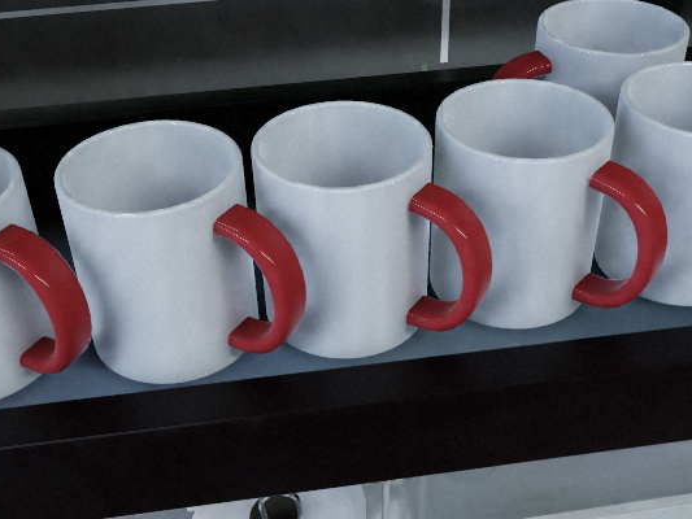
How much distance lies between point (423, 104) and point (214, 452), point to point in centimeters?
Approx. 32.8 cm
How much distance lies between the mug at (343, 235) and point (566, 169), point to point in centimeters?
Approx. 10.2 cm
How much distance lies between point (348, 445) and point (66, 283), point to point in centimeters?
Approx. 14.5 cm
How much distance lies between point (503, 8) and point (605, 34), point to point in centimeters?
Approx. 12.9 cm
